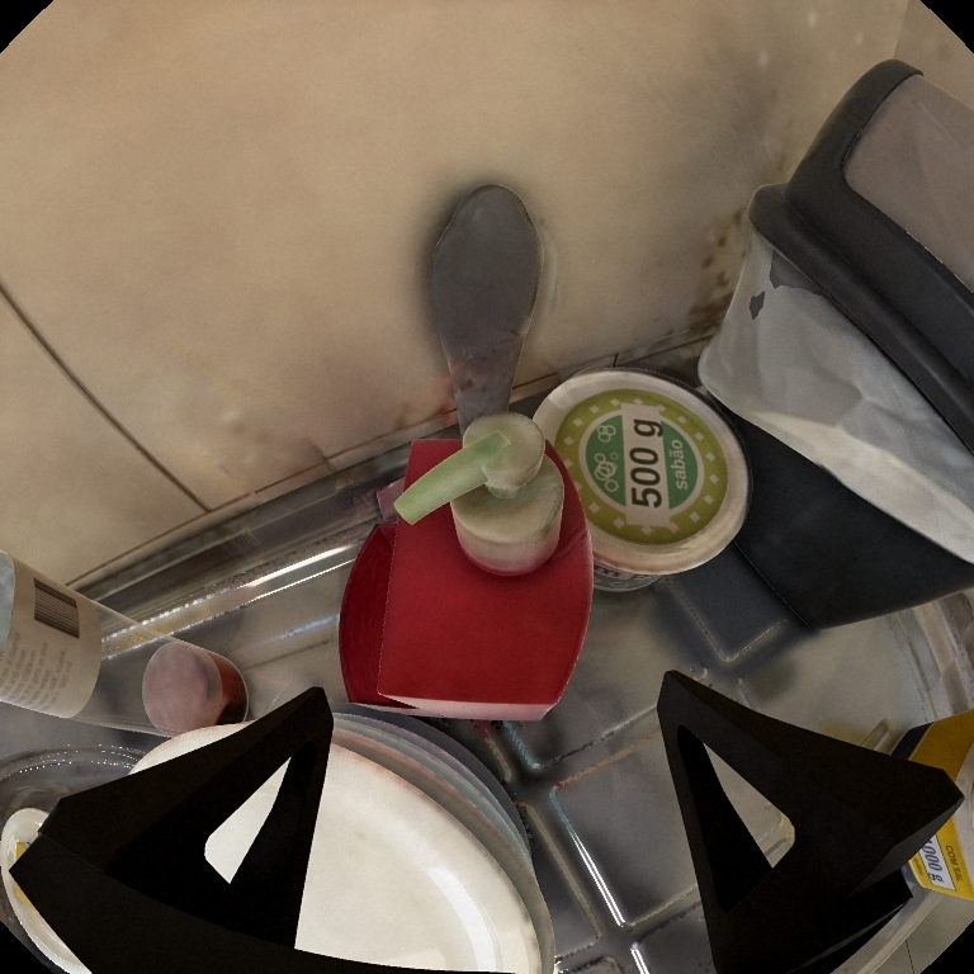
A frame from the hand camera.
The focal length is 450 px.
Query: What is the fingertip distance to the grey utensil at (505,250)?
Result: 7 inches
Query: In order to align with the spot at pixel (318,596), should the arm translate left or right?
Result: left
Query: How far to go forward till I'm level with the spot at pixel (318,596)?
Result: 6 inches
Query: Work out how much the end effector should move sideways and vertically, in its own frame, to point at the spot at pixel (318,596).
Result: left: 4 inches, then down: 3 inches
